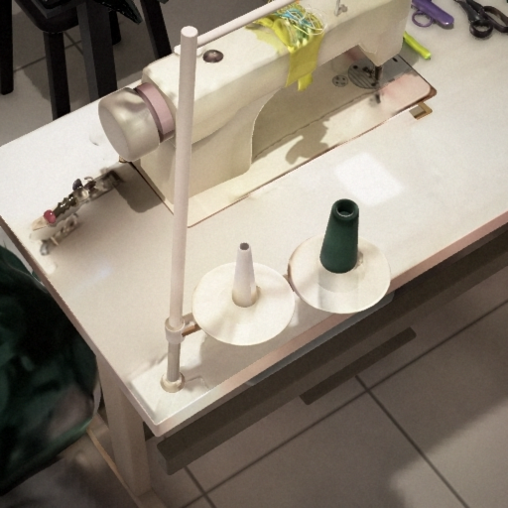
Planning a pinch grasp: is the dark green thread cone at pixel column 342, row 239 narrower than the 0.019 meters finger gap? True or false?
False.
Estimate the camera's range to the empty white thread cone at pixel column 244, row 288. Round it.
1.4 meters.
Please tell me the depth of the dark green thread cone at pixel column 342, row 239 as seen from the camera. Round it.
1.4 meters.
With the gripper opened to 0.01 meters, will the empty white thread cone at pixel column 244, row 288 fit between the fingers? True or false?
False.
